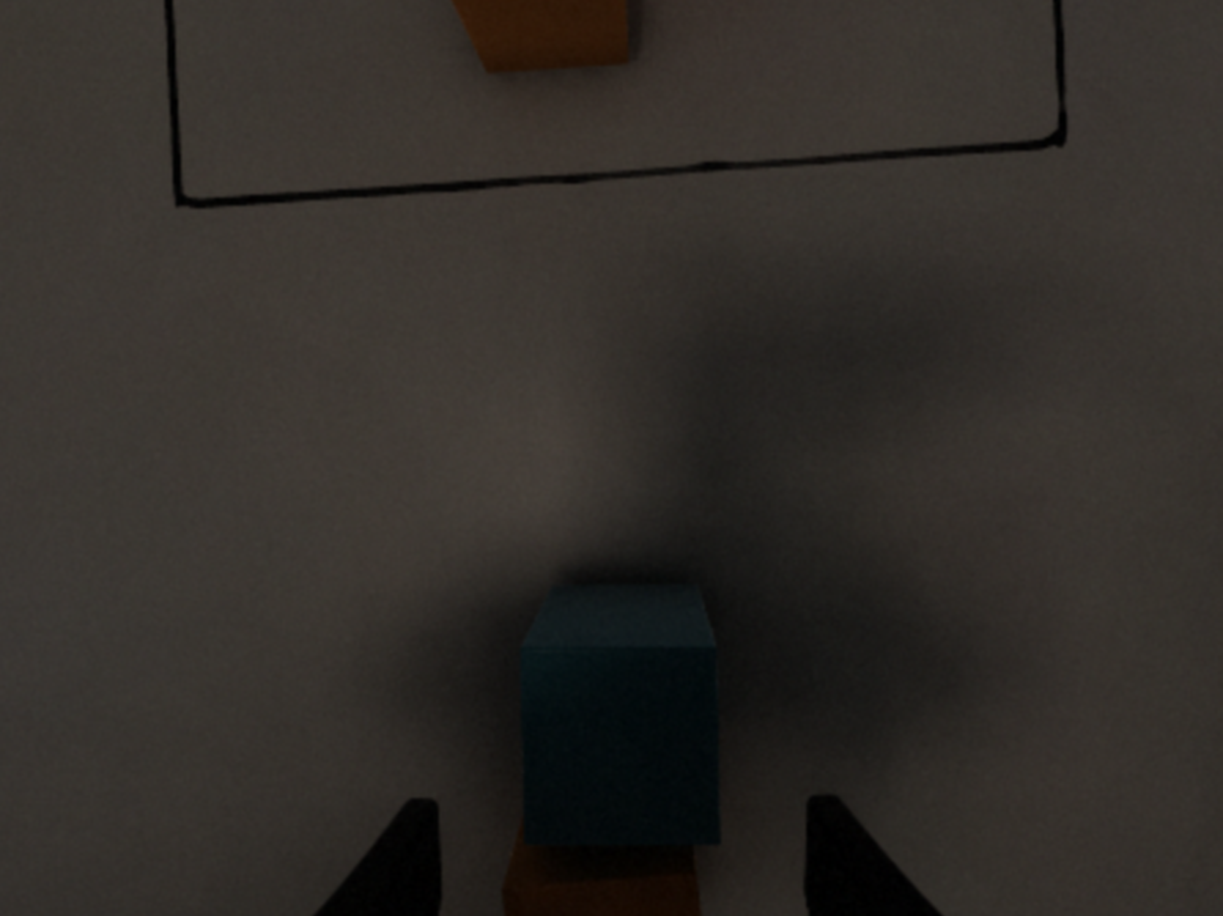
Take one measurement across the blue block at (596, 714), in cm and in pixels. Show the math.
Actual span ≈ 4.0 cm
Edge pixels: (521, 714), (717, 714)
Span in the image = 717 - 521 = 196 px
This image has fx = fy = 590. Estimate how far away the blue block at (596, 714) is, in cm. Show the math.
Depth = focal length · actual span / span in the image = 590 · 4.0 / 196 = 12.0 cm
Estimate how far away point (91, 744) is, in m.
0.164
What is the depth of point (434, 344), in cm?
16.4
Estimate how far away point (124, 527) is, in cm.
16.5
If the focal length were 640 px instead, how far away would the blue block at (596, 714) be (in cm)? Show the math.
Depth = focal length · actual span / span in the image = 640 · 4.0 / 196 = 13.1 cm
